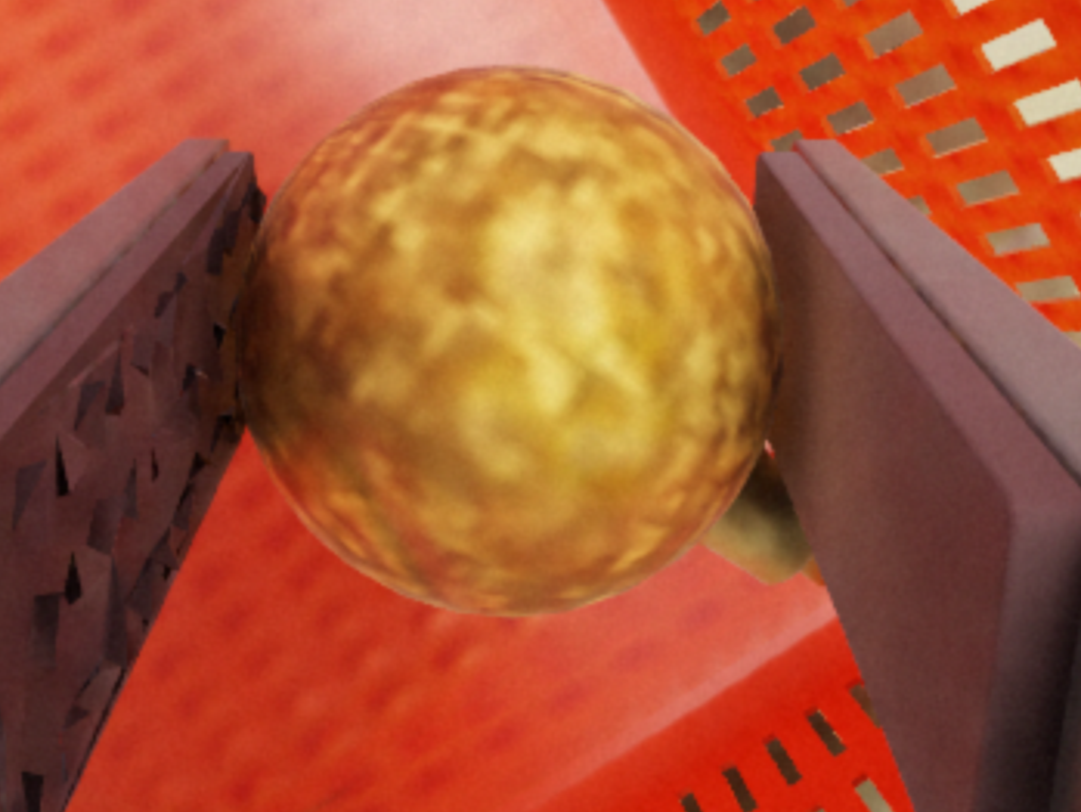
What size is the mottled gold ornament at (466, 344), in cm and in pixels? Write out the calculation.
True span ≈ 3.5 cm
Opposite edges: (235, 370), (783, 310)
Span in the image = √((783 − 235)² + (370 − 310)²) = 551 px
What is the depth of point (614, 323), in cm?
7.2
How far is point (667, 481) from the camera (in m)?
0.075
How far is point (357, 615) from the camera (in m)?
0.191
